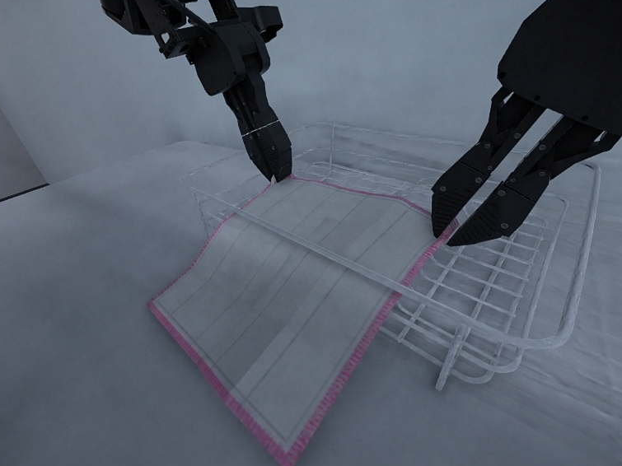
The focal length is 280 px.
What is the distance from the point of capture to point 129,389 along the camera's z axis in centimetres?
23.8

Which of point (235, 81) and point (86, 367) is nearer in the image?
point (86, 367)

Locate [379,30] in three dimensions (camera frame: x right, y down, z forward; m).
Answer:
(0.103, -0.311, 0.431)

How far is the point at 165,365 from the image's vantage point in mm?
255

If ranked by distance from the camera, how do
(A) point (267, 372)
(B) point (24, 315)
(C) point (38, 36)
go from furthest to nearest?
1. (C) point (38, 36)
2. (B) point (24, 315)
3. (A) point (267, 372)

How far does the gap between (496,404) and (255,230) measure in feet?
0.84

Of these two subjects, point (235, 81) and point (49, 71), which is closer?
point (235, 81)

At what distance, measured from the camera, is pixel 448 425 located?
0.21m

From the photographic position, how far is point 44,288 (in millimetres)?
343

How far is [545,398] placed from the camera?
0.22m

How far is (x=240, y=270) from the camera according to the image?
29.1cm

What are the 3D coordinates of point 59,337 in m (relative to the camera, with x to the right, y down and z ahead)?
(-0.262, 0.109, 0.283)

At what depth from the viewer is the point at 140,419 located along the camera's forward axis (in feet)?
0.72

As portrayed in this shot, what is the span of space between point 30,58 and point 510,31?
1.87 meters

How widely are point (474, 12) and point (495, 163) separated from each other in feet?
0.96

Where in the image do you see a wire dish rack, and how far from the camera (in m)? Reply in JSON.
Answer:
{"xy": [469, 322], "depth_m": 0.168}

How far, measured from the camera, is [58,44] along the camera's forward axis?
1.02 meters

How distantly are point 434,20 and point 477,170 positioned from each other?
0.993 feet
